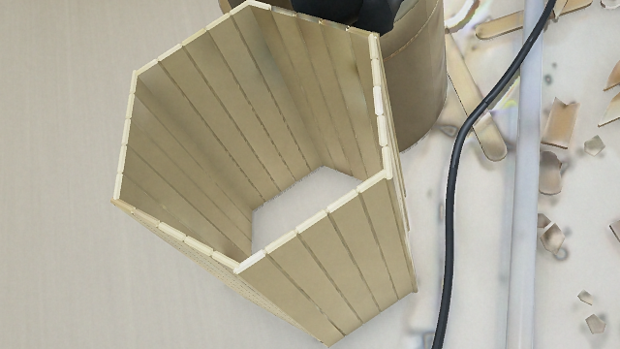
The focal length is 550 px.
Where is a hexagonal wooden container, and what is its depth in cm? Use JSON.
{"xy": [288, 80], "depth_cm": 20.5}
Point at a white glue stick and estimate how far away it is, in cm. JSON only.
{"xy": [532, 70], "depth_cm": 25.0}
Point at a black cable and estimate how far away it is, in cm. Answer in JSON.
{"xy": [499, 86], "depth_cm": 25.1}
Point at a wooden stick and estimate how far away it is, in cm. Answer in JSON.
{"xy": [513, 23], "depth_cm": 27.5}
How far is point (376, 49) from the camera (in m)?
0.150
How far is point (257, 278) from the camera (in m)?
0.139
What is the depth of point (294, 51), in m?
0.182
